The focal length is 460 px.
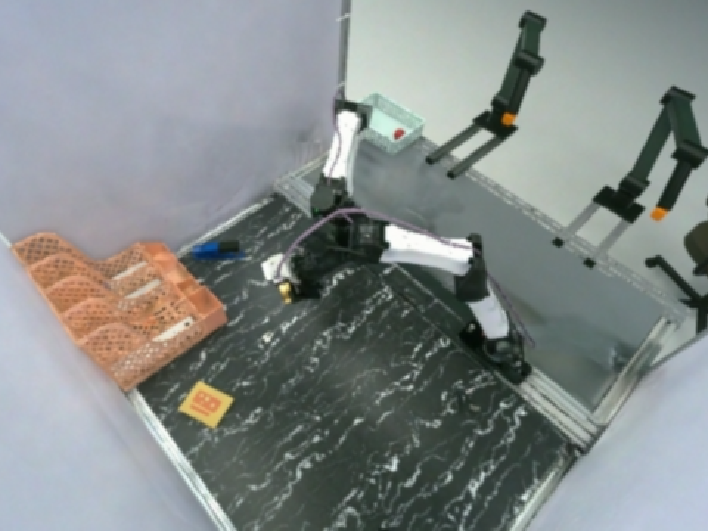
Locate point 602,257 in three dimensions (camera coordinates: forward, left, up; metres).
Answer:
(1.497, -0.789, 0.025)

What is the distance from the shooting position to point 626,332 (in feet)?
4.379

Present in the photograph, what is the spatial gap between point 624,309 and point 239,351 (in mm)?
1118

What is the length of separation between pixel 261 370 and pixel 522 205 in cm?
104.3

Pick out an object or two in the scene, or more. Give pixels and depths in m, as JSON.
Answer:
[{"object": "orange file organizer", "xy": [176, 275], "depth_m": 1.317}, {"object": "pale mint basket", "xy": [379, 124], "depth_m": 1.802}]

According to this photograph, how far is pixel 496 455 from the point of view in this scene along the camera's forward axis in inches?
43.53

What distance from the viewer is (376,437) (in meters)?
1.106

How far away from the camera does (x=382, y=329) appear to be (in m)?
1.277

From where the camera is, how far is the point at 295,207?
1.519 meters

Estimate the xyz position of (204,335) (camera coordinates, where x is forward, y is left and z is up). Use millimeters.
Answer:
(1212, 406, -189)

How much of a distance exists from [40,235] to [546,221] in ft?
4.850

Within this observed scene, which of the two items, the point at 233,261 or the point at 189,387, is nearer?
the point at 189,387

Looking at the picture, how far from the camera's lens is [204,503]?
1.003 meters

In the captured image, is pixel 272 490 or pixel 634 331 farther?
pixel 634 331

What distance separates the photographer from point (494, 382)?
1.213 m

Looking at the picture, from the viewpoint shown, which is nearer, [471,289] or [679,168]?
[471,289]

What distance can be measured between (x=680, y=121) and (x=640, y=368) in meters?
0.712

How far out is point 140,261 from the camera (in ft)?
4.340
